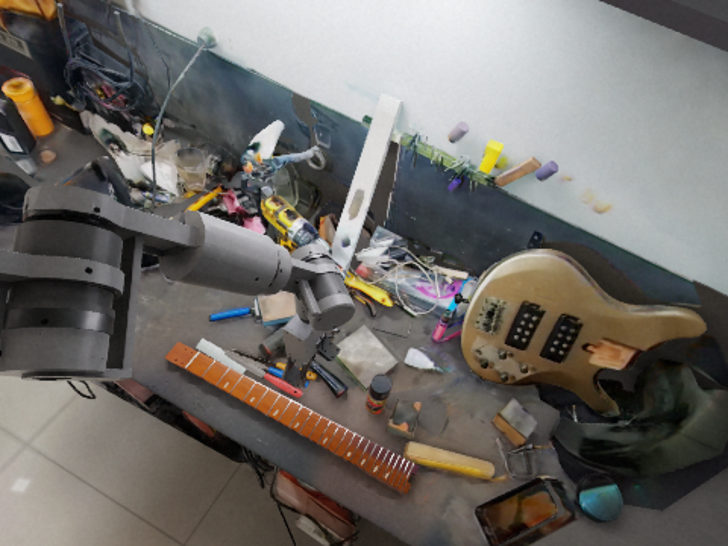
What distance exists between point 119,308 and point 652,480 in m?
1.056

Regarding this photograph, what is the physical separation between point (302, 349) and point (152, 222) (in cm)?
38.8

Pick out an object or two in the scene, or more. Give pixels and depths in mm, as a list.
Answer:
- dark green cover (689,436): 961 mm

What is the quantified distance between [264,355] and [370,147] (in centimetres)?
48.2

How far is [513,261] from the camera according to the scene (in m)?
0.932

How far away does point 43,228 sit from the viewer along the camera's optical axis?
0.374 metres

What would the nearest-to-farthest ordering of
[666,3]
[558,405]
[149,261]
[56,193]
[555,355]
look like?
1. [56,193]
2. [666,3]
3. [555,355]
4. [558,405]
5. [149,261]

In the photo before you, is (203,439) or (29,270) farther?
(203,439)

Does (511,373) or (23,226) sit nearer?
(23,226)

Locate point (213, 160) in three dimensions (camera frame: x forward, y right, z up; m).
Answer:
(1.280, -0.381, 0.289)

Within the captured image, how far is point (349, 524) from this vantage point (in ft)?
3.959

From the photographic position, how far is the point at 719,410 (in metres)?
0.967

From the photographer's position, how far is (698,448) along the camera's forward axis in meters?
0.955

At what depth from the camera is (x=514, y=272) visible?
0.937 metres

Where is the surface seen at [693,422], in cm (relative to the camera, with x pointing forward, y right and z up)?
(96.6, 70.3, -31.8)

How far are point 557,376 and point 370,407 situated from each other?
39.8cm

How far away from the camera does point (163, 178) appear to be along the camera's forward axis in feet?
4.224

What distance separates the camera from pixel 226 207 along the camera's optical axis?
1.248m
